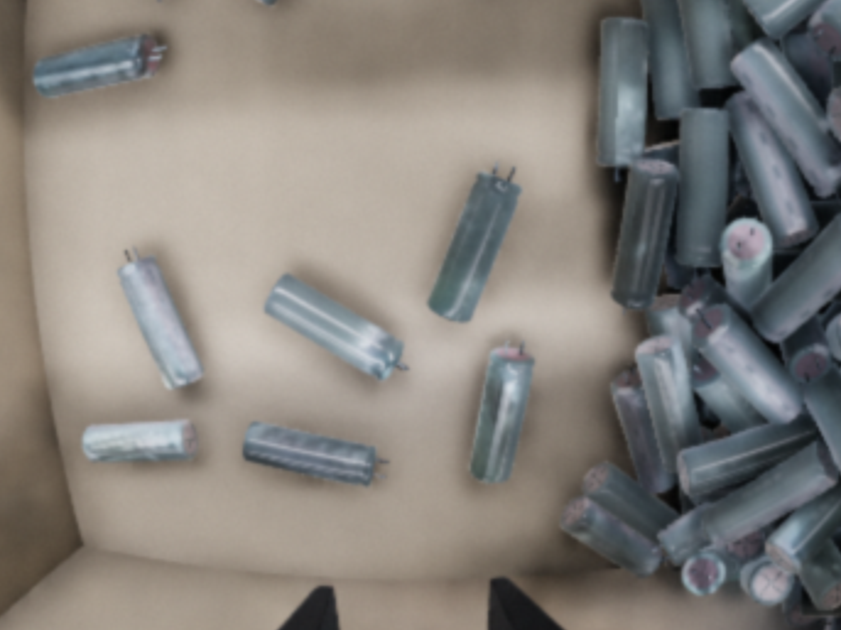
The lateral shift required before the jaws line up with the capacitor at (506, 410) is 0.03 m right.
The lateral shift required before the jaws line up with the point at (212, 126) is 0.06 m left.
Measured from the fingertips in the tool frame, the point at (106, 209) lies 0.10 m left, 0.06 m up and 0.10 m forward.
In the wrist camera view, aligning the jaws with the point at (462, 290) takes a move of 0.02 m right and 0.04 m up.
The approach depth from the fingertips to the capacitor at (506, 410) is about 0.07 m.
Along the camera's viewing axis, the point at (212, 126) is 0.17 m out.
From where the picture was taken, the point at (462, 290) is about 0.16 m away.
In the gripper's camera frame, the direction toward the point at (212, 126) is up.
